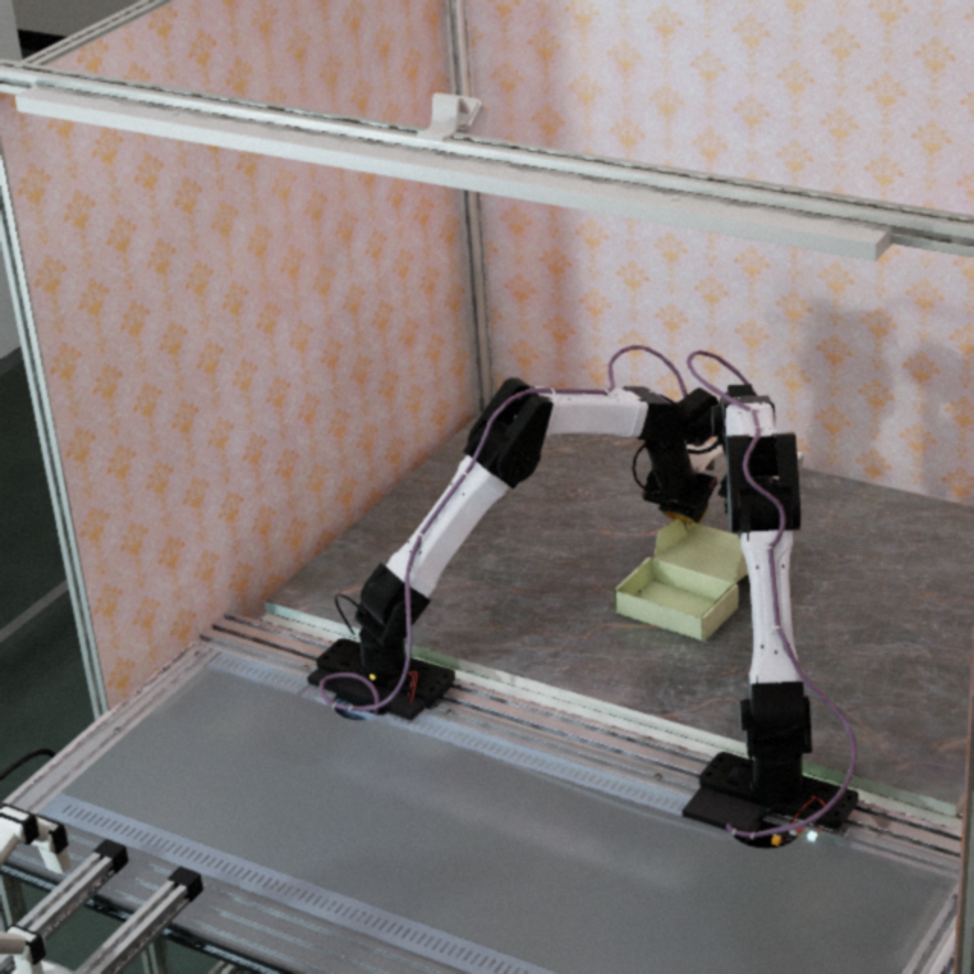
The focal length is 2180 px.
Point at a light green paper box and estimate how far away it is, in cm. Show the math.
Position in the image: (685, 547)
Edge pixels: (641, 563), (738, 593)
Span in pixels = √((738 - 641)² + (593 - 563)²) = 102 px
True span ≈ 15.7 cm
Distance from the camera = focal length × true span / span in pixels = 2180 × 15.7 / 102 = 335.5 cm
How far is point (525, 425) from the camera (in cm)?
300.0
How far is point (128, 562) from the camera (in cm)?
306.2
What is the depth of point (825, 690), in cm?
302.9
